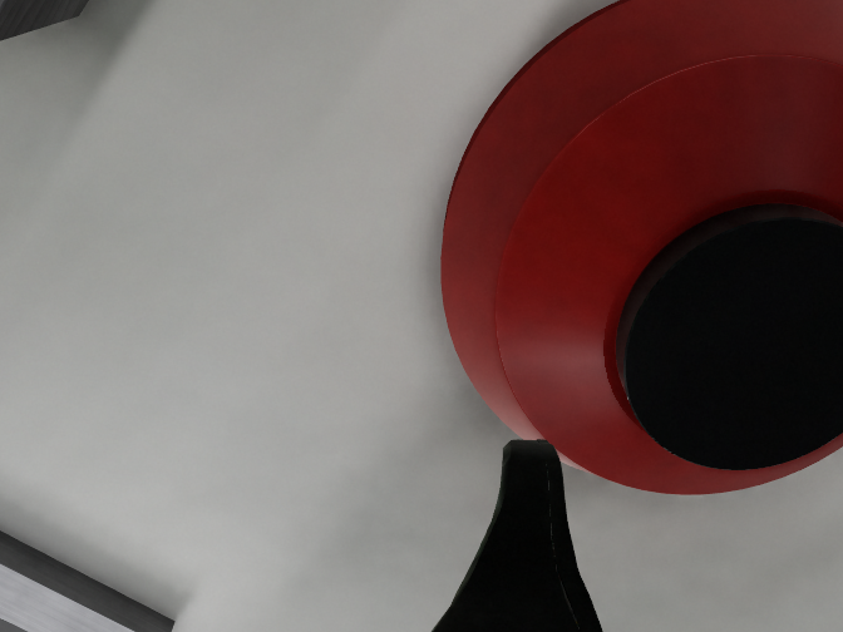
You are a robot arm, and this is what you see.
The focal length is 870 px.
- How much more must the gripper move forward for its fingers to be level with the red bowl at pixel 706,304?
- around 26 millimeters
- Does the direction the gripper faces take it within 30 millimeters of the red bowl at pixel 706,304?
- yes
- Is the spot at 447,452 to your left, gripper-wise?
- yes
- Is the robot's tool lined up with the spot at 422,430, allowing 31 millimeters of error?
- no
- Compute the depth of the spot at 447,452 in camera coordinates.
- around 214 millimeters
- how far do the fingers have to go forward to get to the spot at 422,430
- around 79 millimeters
